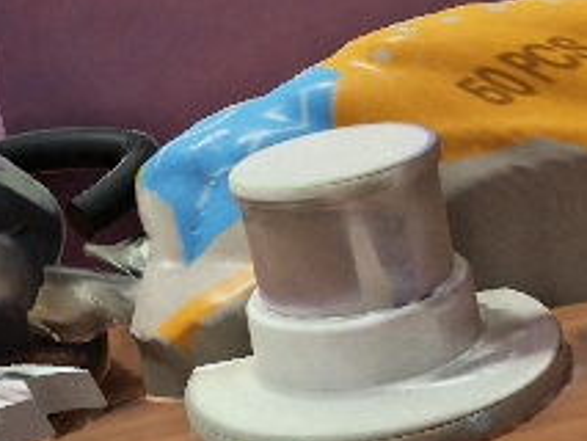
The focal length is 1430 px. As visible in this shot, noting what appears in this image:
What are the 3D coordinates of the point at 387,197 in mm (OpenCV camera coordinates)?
(22, -6, 342)

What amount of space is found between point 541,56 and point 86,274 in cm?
14.1

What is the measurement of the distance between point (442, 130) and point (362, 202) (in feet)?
0.211

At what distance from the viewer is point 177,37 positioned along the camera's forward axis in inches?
18.72

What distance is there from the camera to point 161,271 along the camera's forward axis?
15.89 inches

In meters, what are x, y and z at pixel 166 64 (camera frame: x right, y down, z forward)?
(-0.042, -0.052, 0.477)

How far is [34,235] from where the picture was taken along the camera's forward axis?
39.4cm

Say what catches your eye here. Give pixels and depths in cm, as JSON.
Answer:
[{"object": "white cylinder", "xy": [332, 304], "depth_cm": 34.8}]

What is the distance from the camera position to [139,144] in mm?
452

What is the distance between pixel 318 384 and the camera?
35.1cm

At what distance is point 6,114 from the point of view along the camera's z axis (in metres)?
0.468

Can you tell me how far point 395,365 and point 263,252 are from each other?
4.3 centimetres

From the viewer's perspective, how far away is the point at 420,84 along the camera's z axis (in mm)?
400

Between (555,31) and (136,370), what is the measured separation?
156 millimetres

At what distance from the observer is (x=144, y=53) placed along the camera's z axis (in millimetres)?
474
